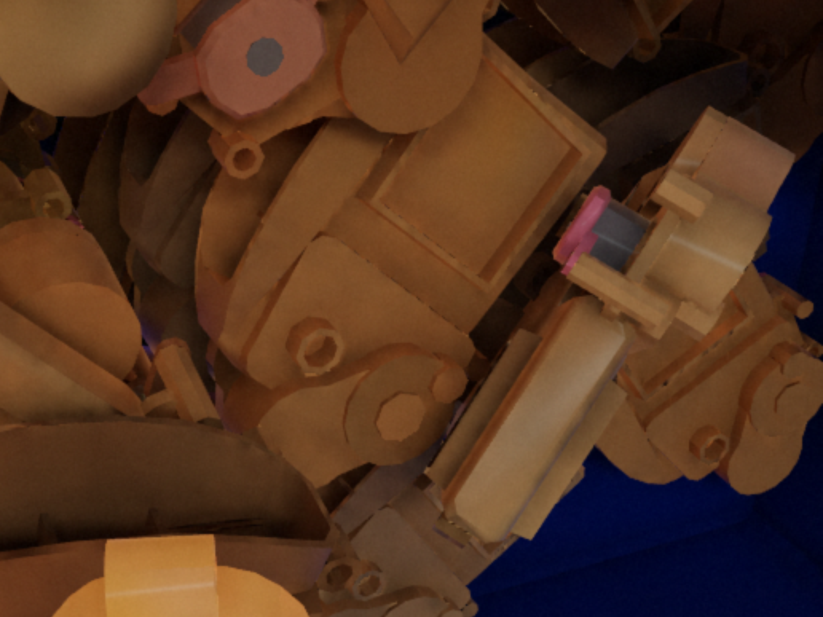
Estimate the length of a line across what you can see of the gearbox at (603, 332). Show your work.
Actual span ≈ 10.2 cm
Edges: (482, 541), (729, 116)
Span in the image = √((729 - 482)² + (541 - 116)²) = 492 px
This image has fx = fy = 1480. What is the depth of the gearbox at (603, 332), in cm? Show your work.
Depth = focal length · actual span / span in the image = 1480 · 10.2 / 492 = 30.7 cm
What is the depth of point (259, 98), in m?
0.239
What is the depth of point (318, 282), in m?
0.304
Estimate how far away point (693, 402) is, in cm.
44.6
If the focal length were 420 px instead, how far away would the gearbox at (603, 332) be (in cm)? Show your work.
Depth = focal length · actual span / span in the image = 420 · 10.2 / 492 = 8.7 cm
